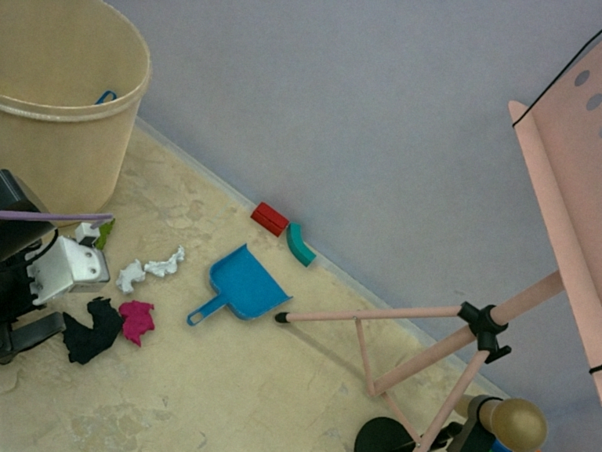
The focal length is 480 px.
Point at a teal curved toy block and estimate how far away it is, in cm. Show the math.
Location: (299, 253)
Edge pixels: (289, 225), (309, 265)
Size in pixels = sqrt((309 - 289)^2 + (265 - 225)^2) = 45 px
Actual size ≈ 8.2 cm
Depth = focal length * actual size / size in pixels = 480 * 8.2 / 45 = 87.5 cm
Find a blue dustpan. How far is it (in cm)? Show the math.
Location: (229, 283)
Edge pixels: (211, 265), (247, 320)
Size in pixels = sqrt((247 - 211)^2 + (320 - 265)^2) = 66 px
Actual size ≈ 10.0 cm
Depth = focal length * actual size / size in pixels = 480 * 10.0 / 66 = 72.7 cm
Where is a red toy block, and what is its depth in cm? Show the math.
Location: (261, 211)
Edge pixels: (255, 208), (284, 229)
Size in pixels = sqrt((284 - 255)^2 + (229 - 208)^2) = 36 px
Actual size ≈ 6.2 cm
Depth = focal length * actual size / size in pixels = 480 * 6.2 / 36 = 82.7 cm
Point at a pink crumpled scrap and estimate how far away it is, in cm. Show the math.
Location: (140, 311)
Edge pixels: (136, 300), (137, 345)
Size in pixels = sqrt((137 - 136)^2 + (345 - 300)^2) = 45 px
Actual size ≈ 6.1 cm
Depth = focal length * actual size / size in pixels = 480 * 6.1 / 45 = 65.1 cm
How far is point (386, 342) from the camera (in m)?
0.824
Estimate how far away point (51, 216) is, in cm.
34.8
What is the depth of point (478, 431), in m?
0.529
